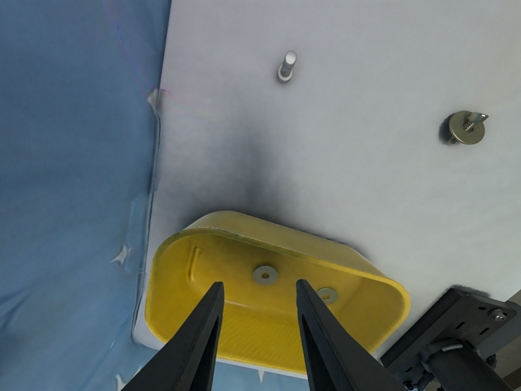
the bolt at (283, 72) up/down offset (gripper frame) (cm; count down as positive):
-12
the washer at (454, 127) side relative to gripper (left/right):
right
the small bolt at (477, 115) left-right relation to gripper:
right
